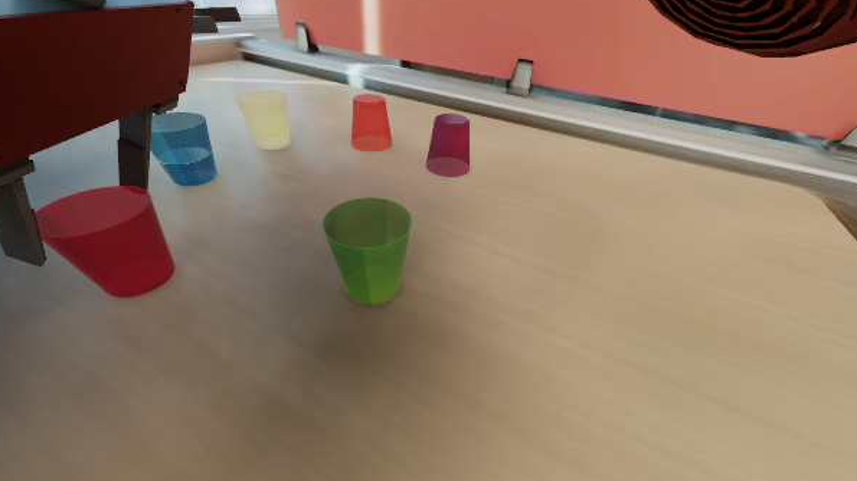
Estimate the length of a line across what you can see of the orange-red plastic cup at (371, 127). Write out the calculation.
Actual size ≈ 9.9 cm
Edges: (371, 93), (371, 150)
Apparent size = 150 - 93 = 57 px
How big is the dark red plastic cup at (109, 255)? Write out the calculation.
Actual size ≈ 10.2 cm
Edges: (86, 190), (124, 297)
Apparent size = √((124 - 86)² + (297 - 190)²) = 114 px
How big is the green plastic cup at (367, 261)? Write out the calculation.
Actual size ≈ 10.2 cm
Edges: (367, 197), (367, 303)
Apparent size = 303 - 197 = 106 px
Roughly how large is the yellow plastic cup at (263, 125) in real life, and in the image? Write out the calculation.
Actual size ≈ 10.5 cm
Edges: (260, 90), (265, 149)
Apparent size = √((265 - 260)² + (149 - 90)²) = 59 px
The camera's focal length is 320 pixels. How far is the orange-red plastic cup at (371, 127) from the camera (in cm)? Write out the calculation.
Distance = focal length · actual size / apparent size = 320 · 9.9 / 57 = 55.6 cm
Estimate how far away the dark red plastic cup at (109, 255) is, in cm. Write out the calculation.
Distance = focal length · actual size / apparent size = 320 · 10.2 / 114 = 28.6 cm
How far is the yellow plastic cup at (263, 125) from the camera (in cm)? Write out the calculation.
Distance = focal length · actual size / apparent size = 320 · 10.5 / 59 = 56.9 cm
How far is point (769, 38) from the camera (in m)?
0.085
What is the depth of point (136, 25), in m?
0.206
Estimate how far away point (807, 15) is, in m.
0.076
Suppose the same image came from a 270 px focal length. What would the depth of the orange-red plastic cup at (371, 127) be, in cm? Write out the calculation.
Distance = focal length · actual size / apparent size = 270 · 9.9 / 57 = 46.9 cm
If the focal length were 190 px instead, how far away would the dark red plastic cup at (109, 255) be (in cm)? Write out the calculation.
Distance = focal length · actual size / apparent size = 190 · 10.2 / 114 = 17.0 cm
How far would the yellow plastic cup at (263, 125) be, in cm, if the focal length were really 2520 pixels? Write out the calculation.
Distance = focal length · actual size / apparent size = 2520 · 10.5 / 59 = 448.5 cm
